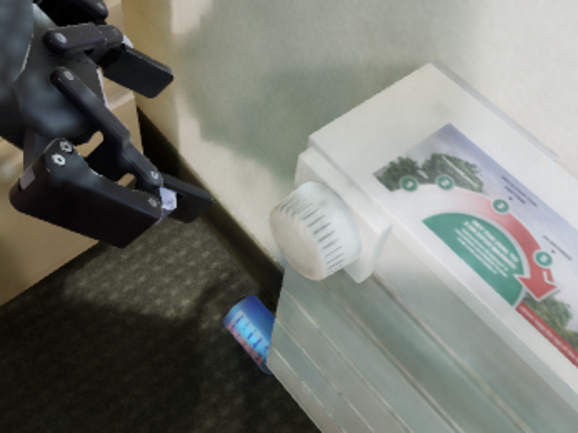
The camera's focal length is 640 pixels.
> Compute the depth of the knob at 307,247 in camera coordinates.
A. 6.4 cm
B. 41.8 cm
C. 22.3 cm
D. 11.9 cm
B
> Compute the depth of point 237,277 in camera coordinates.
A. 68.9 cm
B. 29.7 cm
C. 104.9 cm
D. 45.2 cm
C
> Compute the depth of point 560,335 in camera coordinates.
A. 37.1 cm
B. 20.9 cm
A
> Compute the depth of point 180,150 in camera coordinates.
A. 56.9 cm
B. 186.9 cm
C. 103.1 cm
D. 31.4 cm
C
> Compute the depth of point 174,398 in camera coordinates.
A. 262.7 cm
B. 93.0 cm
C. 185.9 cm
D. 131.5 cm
B
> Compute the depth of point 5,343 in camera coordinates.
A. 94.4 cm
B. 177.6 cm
A
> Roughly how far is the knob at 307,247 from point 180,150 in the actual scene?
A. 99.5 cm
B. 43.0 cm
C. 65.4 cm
C
